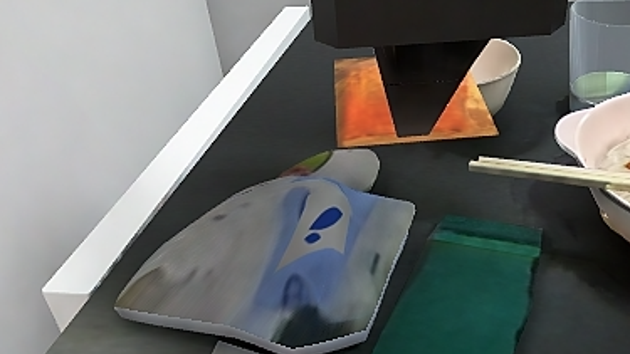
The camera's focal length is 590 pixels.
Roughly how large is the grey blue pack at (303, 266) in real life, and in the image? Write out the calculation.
Real span ≈ 12.3 cm
Opposite edges: (175, 236), (386, 286)
Apparent span = sqrt((386 - 175)^2 + (286 - 236)^2) = 217 px
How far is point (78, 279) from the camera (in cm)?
36.7
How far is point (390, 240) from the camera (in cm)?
32.9
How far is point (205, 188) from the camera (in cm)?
44.4
